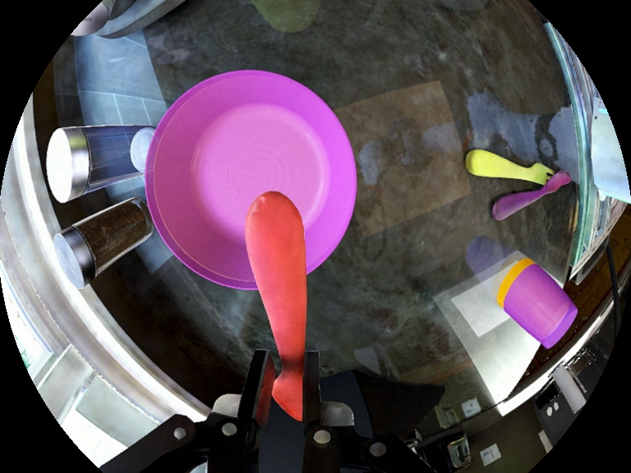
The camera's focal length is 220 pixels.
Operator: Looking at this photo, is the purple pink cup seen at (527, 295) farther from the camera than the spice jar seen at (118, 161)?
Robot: yes
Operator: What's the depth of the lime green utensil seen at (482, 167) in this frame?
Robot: 0.142 meters
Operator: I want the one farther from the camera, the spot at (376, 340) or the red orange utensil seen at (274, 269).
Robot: the spot at (376, 340)
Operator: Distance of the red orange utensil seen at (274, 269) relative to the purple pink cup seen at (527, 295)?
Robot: 0.265 meters
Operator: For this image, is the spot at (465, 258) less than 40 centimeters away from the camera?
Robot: yes
